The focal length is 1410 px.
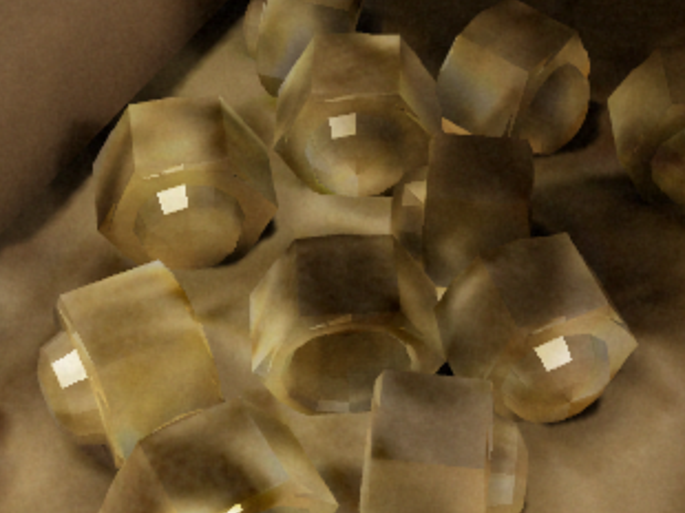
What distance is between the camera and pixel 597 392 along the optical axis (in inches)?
6.82

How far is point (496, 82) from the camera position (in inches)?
7.87

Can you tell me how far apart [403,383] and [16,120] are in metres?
0.070

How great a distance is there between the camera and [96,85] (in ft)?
0.692

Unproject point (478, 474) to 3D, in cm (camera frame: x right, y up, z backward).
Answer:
(1.5, -2.4, -15.4)

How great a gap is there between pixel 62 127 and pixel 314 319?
6.0 cm

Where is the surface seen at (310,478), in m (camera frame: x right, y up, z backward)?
(-0.004, -0.025, -0.161)

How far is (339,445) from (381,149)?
4.3 centimetres

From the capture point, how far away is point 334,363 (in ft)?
0.607

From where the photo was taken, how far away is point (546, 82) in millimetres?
201

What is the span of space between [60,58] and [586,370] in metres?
0.086

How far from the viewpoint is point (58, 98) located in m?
0.203

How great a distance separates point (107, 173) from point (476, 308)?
0.180ft

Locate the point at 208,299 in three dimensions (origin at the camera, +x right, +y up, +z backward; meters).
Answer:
(-0.018, -0.006, -0.195)

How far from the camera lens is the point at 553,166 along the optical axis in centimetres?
21.2

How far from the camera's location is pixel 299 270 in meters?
0.173

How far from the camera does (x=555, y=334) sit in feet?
0.554

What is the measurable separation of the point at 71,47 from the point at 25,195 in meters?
0.022
